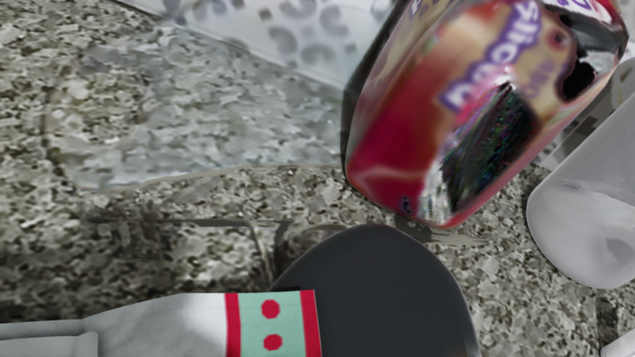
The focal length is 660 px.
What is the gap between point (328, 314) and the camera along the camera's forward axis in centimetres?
29.2

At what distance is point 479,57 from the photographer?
34.9 cm

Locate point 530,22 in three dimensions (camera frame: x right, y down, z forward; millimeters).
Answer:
(109, -80, 335)

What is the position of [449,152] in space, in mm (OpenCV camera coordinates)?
(79, -16, 391)

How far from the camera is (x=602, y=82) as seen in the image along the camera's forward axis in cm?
36.3

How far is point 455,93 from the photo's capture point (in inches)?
14.42

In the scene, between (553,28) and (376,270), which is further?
(553,28)

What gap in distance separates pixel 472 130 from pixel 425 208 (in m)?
0.079

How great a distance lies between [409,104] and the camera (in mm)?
386

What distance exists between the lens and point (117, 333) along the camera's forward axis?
0.951 feet

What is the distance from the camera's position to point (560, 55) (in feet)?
1.111

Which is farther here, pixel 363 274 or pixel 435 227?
pixel 435 227

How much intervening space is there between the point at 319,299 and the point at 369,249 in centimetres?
4.3

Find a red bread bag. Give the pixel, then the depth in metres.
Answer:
(460, 128), 0.376 metres

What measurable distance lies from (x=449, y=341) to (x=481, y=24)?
0.163m

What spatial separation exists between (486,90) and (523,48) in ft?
0.095

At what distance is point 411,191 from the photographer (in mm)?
425

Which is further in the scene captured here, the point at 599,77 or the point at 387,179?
the point at 387,179
